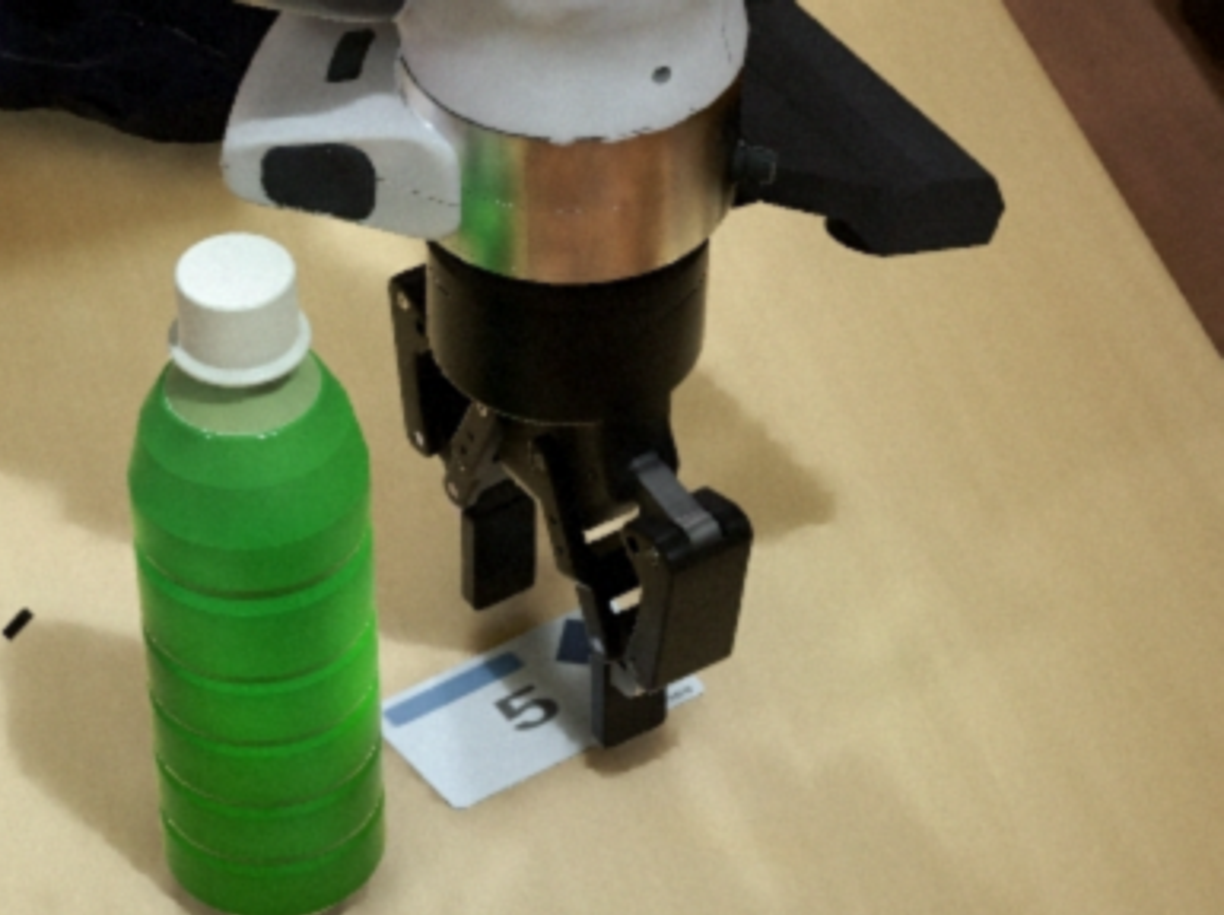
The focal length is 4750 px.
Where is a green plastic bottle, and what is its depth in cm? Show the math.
Position in the image: (297, 684)
Opposite edges: (143, 647), (378, 631)
Span in pixels = √((378 - 143)² + (647 - 631)²) = 236 px
True span ≈ 6.2 cm
Depth = focal length · true span / span in pixels = 4750 · 6.2 / 236 = 124.8 cm
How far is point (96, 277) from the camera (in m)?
1.509
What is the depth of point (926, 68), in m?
1.562
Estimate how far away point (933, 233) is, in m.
1.236
